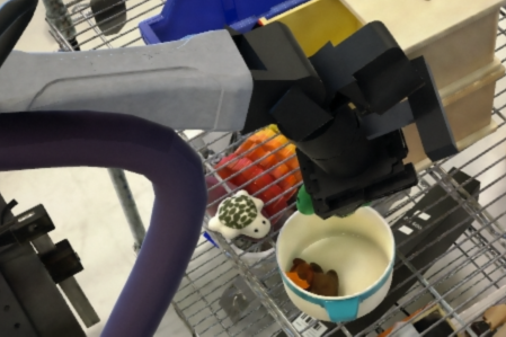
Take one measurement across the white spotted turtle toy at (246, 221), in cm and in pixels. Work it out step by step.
Real size ≈ 6.6 cm
Edge pixels: (218, 205), (268, 233)
Apparent size = √((268 − 218)² + (233 − 205)²) = 57 px
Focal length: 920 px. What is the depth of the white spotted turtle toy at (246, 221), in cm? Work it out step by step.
Distance from the camera = focal length × real size / apparent size = 920 × 6.6 / 57 = 106.5 cm
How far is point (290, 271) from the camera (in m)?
0.990
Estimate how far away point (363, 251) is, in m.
1.031
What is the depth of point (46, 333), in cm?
93.8
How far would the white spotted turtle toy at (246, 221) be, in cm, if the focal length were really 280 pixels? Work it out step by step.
Distance from the camera = focal length × real size / apparent size = 280 × 6.6 / 57 = 32.4 cm
